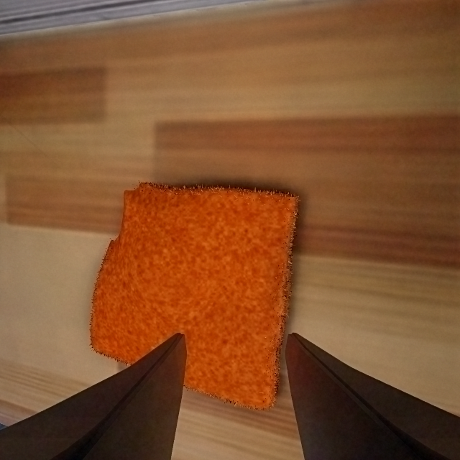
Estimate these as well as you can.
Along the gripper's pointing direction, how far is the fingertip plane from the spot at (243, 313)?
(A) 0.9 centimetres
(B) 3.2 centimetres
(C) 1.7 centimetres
(B) 3.2 centimetres
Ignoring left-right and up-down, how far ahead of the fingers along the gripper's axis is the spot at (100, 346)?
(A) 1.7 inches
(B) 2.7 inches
(A) 1.7 inches
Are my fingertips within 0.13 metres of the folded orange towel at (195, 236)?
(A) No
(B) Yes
(B) Yes
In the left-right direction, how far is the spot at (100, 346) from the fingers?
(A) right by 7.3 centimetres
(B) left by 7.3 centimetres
(B) left by 7.3 centimetres
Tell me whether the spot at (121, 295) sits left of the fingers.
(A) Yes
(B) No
(A) Yes
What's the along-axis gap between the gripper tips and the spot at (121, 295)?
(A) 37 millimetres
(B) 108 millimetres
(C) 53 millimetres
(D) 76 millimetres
(C) 53 millimetres
